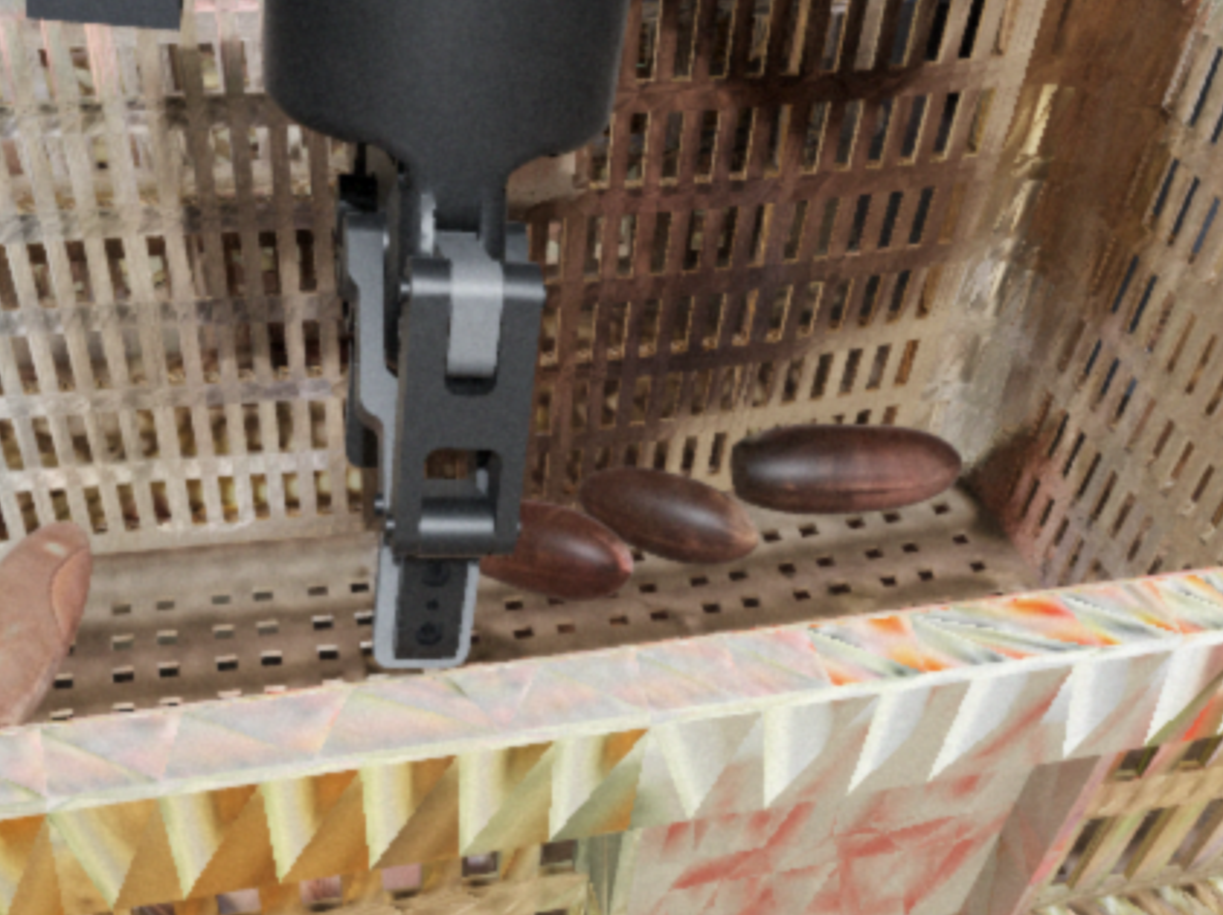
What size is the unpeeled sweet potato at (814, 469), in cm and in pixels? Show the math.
True size ≈ 10.6 cm
Edges: (729, 469), (961, 469)
Apparent size = 961 - 729 = 232 px
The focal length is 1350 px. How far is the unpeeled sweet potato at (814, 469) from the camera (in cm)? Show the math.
Depth = focal length × true size / apparent size = 1350 × 10.6 / 232 = 61.7 cm
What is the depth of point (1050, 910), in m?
0.29
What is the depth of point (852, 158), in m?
0.55
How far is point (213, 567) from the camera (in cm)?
60.4
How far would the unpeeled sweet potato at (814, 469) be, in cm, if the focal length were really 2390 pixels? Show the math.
Depth = focal length × true size / apparent size = 2390 × 10.6 / 232 = 109.2 cm
